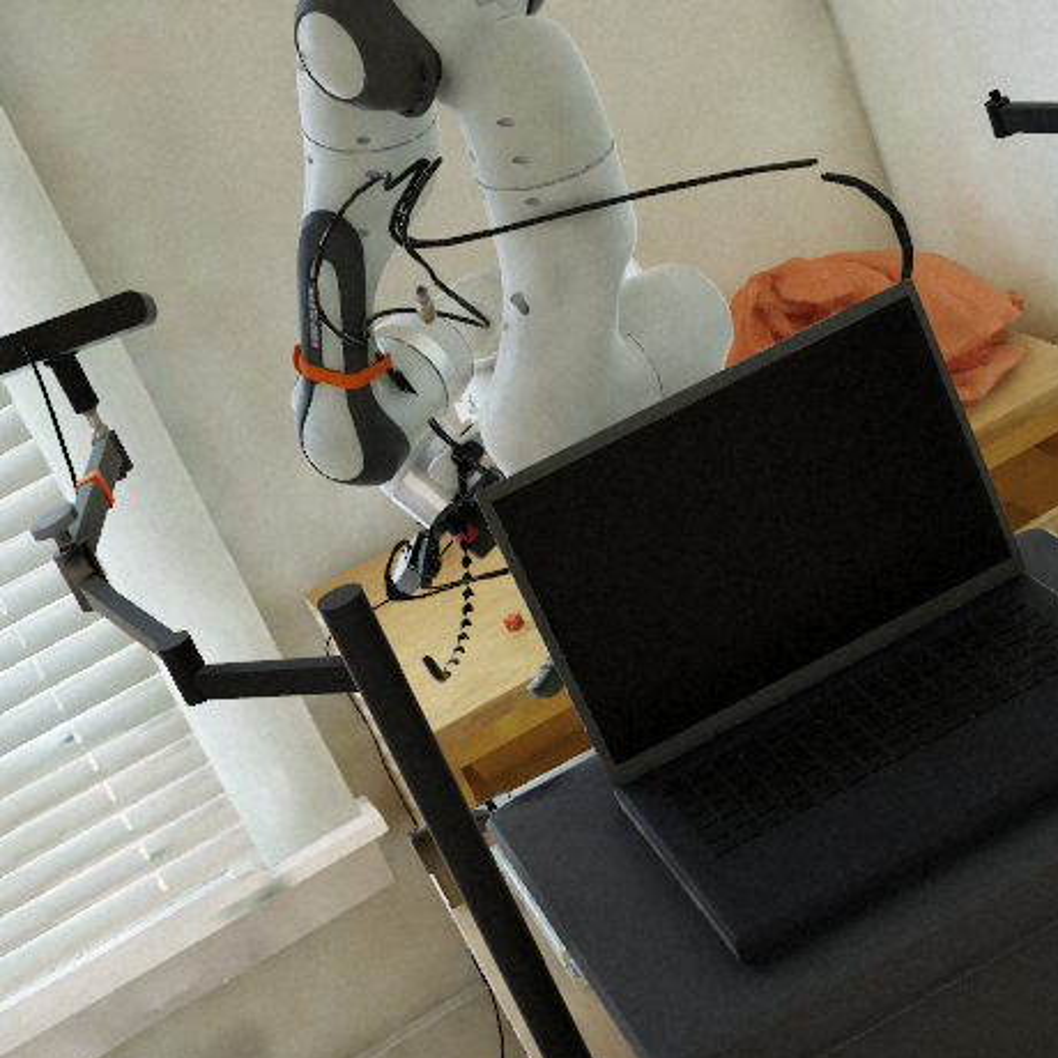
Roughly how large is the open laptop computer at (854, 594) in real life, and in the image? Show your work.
Physical size: about 34.9 cm
Edge pixels: (591, 741), (1004, 511)
Size in pixels = sqrt((1004 - 591)^2 + (741 - 511)^2) = 473 px
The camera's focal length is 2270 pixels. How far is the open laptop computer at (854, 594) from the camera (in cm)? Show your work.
Depth = focal length * physical size / size in pixels = 2270 * 34.9 / 473 = 167.5 cm
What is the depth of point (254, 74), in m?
2.437
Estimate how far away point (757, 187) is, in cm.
273.6
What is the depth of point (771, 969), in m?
1.414
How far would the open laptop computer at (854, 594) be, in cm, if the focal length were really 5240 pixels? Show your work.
Depth = focal length * physical size / size in pixels = 5240 * 34.9 / 473 = 386.6 cm
